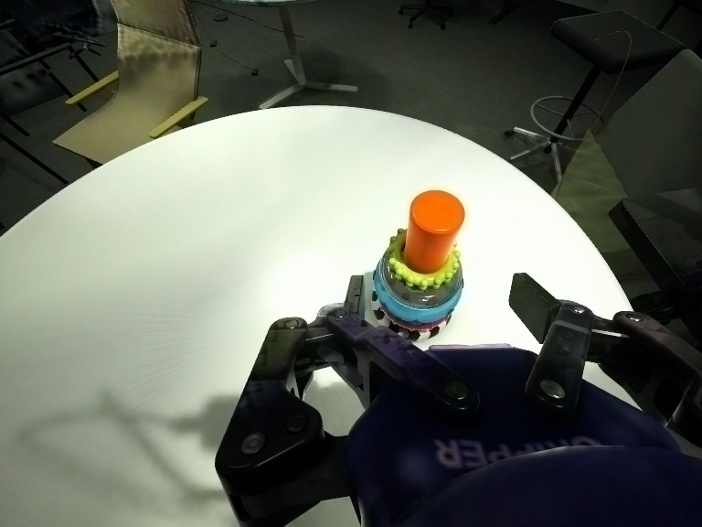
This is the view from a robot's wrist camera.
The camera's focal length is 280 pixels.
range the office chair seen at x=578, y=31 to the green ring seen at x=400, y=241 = 74 inches
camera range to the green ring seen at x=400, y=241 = 10 inches
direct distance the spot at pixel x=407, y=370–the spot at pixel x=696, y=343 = 55 inches
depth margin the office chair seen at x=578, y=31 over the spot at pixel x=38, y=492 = 37 inches
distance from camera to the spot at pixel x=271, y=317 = 15 inches
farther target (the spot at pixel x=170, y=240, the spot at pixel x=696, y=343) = The spot at pixel x=696, y=343
